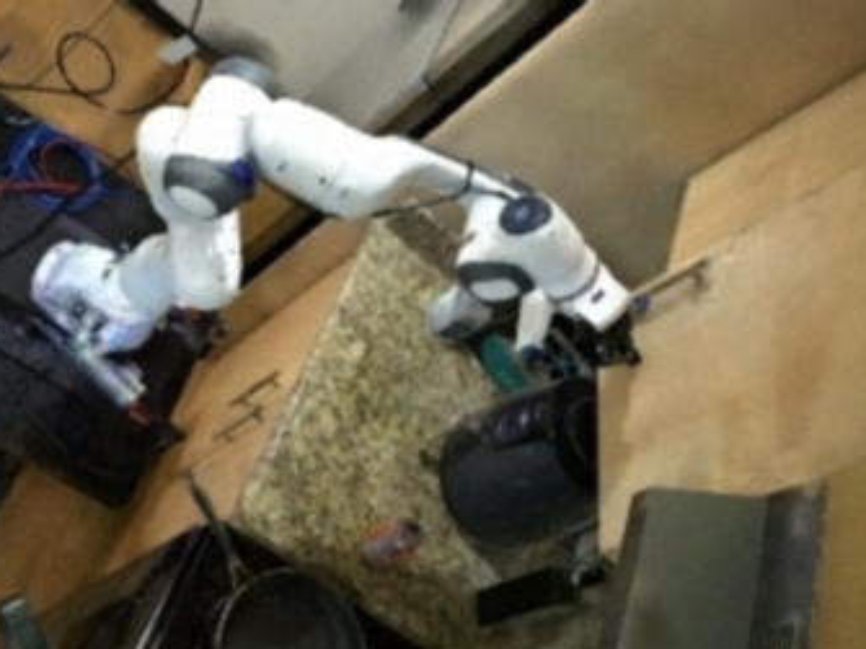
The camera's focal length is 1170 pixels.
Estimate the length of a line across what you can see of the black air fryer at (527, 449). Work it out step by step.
Physical size ≈ 33.0 cm
Endpoints: (527, 387), (527, 550)
Apparent size = 550 − 387 = 163 px
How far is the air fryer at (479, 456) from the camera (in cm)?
216.9
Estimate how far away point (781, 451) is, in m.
1.47
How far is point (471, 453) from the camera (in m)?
2.23
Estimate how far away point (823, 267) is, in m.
1.51
